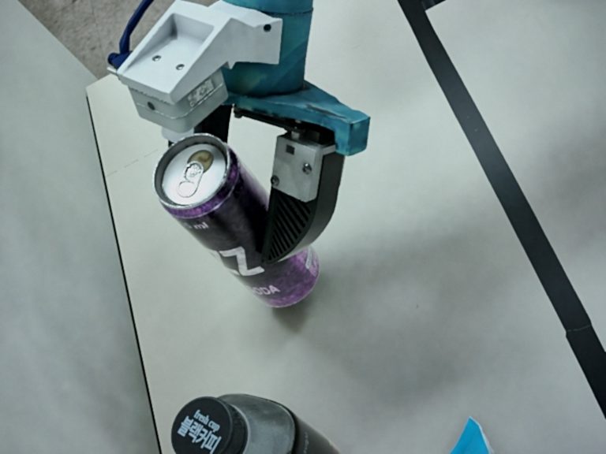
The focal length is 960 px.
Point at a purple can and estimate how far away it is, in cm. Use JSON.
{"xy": [184, 175], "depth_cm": 59.4}
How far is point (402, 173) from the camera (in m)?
0.738
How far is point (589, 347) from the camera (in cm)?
62.6
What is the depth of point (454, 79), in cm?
75.6
